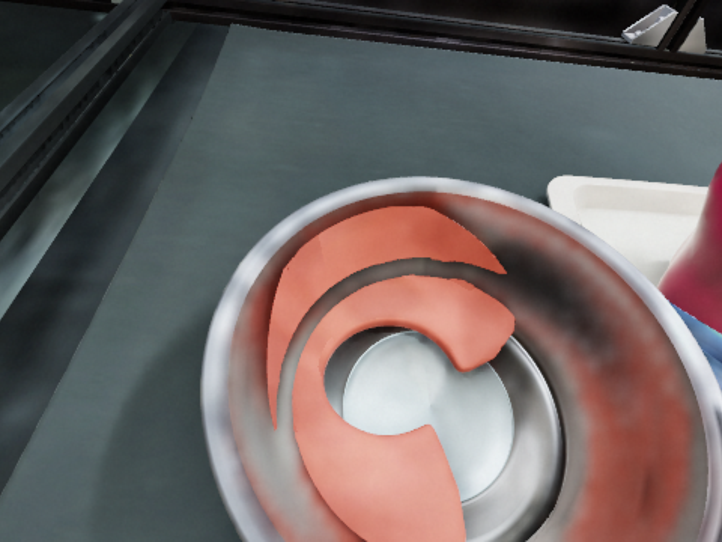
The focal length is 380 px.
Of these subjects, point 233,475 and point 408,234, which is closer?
point 233,475

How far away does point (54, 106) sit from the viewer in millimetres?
191

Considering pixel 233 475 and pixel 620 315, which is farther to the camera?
pixel 620 315

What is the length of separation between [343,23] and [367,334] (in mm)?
290

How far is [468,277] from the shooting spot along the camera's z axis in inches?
5.58

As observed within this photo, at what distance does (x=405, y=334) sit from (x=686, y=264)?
111mm

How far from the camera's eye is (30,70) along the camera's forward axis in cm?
24.8

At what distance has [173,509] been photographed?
10.7 centimetres

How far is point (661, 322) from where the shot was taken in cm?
9.8

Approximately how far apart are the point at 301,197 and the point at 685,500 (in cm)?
17.3

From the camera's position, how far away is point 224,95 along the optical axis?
9.64 inches

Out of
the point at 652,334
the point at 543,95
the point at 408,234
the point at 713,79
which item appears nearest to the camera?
the point at 652,334

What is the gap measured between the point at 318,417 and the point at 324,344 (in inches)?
0.93

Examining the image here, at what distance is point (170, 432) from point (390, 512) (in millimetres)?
69

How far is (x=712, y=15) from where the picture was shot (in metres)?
0.324

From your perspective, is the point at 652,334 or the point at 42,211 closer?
the point at 652,334

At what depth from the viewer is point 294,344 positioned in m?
0.118

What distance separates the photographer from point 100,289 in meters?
0.151

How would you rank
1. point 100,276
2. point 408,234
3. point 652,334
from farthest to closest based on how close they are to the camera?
1. point 100,276
2. point 408,234
3. point 652,334

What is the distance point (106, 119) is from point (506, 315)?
234 millimetres

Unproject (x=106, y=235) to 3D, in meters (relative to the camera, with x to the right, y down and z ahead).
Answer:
(-0.106, -0.015, 0.168)

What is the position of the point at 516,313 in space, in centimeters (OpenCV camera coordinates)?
(5.8, 1.6, 13.7)

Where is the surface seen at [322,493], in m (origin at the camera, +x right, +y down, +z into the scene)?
(-0.009, 0.057, 0.098)
